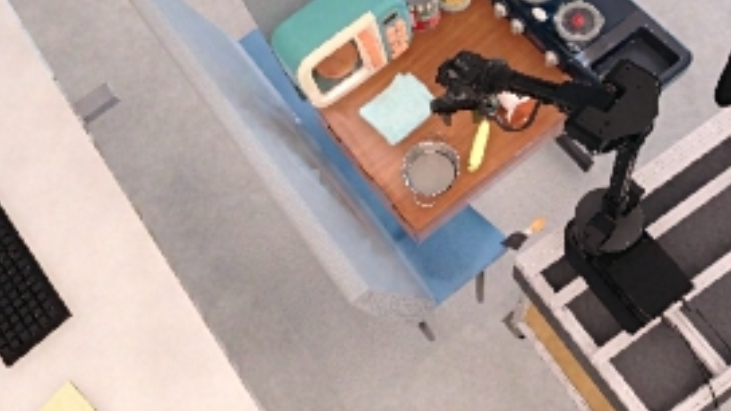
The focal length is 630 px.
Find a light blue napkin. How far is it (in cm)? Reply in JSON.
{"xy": [393, 103], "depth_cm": 114.8}
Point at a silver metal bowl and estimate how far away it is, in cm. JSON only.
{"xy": [425, 167], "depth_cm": 110.7}
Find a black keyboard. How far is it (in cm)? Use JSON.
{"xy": [20, 307], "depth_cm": 106.6}
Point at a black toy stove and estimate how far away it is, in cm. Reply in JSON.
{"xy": [571, 1], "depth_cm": 112.8}
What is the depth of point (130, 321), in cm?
105.2
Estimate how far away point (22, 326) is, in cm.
105.1
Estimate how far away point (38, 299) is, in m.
1.071
